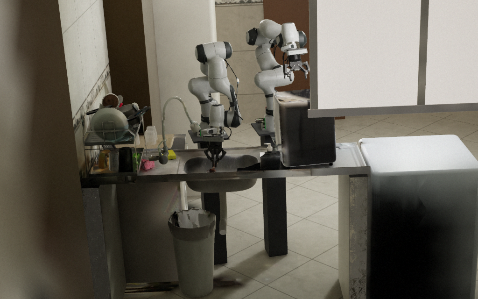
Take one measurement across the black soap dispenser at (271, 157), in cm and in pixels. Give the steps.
Actual size: about 10.9 cm
Edges: (260, 160), (280, 156)
Size in the image = sqrt((280 - 260)^2 + (160 - 156)^2) = 20 px
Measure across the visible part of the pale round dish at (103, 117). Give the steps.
Actual size: about 18.8 cm
Edges: (91, 119), (126, 118)
Size in the image = sqrt((126 - 91)^2 + (119 - 118)^2) = 35 px
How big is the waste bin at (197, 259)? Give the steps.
Actual size: about 55.1 cm
Edges: (192, 207), (192, 296)
Size in the image = 296 - 207 = 89 px
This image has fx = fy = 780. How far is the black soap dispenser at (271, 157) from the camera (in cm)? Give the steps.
Depth = focal length * actual size / size in the image = 780 * 10.9 / 20 = 425.1 cm
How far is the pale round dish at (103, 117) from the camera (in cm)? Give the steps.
Depth = focal length * actual size / size in the image = 780 * 18.8 / 35 = 419.0 cm
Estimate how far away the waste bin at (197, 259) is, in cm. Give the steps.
Depth = focal length * actual size / size in the image = 780 * 55.1 / 89 = 482.9 cm
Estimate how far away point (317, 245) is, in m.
5.437
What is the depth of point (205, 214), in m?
4.872
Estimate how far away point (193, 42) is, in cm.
588.7
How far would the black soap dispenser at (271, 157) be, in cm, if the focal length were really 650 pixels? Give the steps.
Depth = focal length * actual size / size in the image = 650 * 10.9 / 20 = 354.2 cm
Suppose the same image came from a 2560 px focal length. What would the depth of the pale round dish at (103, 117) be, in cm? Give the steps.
Depth = focal length * actual size / size in the image = 2560 * 18.8 / 35 = 1375.1 cm
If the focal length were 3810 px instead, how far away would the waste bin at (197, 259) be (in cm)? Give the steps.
Depth = focal length * actual size / size in the image = 3810 * 55.1 / 89 = 2358.8 cm
